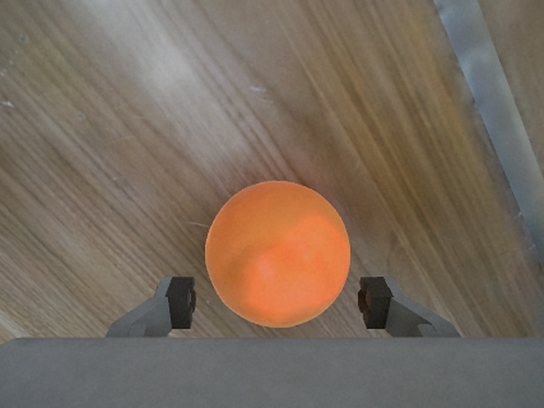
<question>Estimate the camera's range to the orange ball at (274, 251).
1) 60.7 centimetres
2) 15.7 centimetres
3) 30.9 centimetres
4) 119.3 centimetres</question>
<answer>2</answer>
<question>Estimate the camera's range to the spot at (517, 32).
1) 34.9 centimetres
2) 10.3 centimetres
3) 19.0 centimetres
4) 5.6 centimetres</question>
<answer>3</answer>
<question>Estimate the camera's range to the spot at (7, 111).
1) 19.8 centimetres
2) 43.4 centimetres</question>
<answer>1</answer>
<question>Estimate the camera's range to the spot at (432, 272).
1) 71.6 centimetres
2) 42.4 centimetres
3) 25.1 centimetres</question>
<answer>3</answer>
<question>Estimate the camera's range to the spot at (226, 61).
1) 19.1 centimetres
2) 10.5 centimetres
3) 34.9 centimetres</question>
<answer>1</answer>
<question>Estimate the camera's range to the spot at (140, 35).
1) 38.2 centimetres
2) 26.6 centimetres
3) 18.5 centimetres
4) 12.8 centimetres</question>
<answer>3</answer>
